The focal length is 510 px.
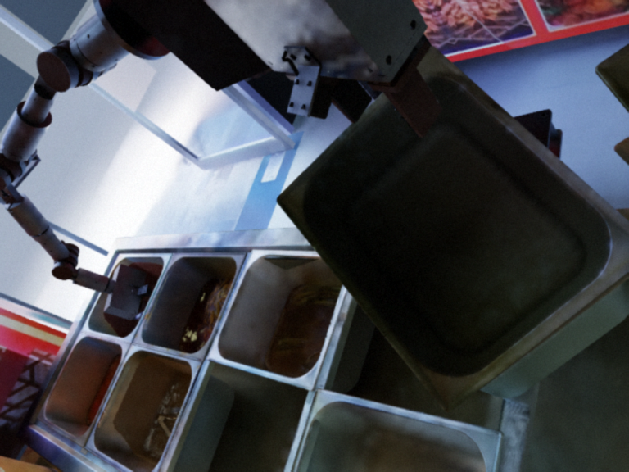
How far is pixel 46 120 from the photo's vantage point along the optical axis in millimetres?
1173

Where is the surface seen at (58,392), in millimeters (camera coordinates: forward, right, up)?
(1498, -745, -457)

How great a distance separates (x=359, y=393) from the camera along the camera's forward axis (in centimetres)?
100.7

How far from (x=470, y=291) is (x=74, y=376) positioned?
1.291m

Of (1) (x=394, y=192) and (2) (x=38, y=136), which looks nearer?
(1) (x=394, y=192)

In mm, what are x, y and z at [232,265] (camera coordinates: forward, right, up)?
(1291, -207, -75)

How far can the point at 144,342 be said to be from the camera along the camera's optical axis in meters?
1.297

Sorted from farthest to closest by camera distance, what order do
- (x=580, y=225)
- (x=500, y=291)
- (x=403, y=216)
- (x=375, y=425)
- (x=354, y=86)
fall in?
(x=375, y=425) > (x=403, y=216) > (x=500, y=291) > (x=580, y=225) > (x=354, y=86)

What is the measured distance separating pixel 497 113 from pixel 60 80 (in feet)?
2.951

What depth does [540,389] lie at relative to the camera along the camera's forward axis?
800 mm

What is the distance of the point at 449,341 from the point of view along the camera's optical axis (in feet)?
2.283

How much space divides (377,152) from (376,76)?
0.386 meters

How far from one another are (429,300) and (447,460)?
0.970 ft

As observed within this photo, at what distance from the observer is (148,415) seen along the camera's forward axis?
4.387 feet

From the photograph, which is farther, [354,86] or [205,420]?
[205,420]

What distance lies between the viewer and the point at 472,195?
0.711 metres

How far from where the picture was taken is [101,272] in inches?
65.04

